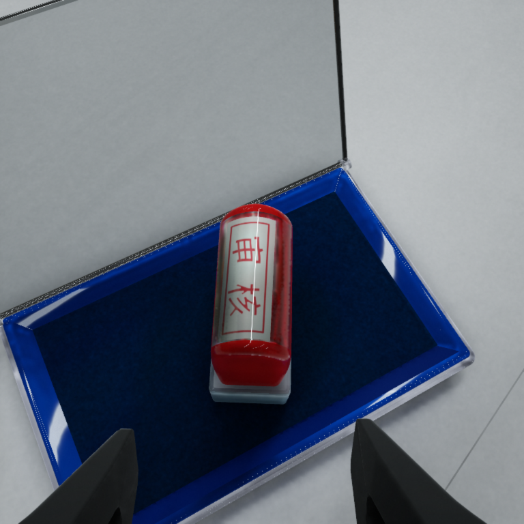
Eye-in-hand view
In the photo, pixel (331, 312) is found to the right of the gripper.
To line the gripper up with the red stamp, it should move 0.2 inches right and 0.7 inches up.
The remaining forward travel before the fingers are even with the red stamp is 0.8 inches.
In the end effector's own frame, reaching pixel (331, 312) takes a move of 1.1 inches right, 0.4 inches down and 2.8 inches forward.
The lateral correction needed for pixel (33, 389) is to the left.
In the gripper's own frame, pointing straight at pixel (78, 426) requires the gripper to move down.
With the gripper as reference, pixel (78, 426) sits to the left.
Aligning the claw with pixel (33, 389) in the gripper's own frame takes 2.7 inches left and 1.0 inches down.
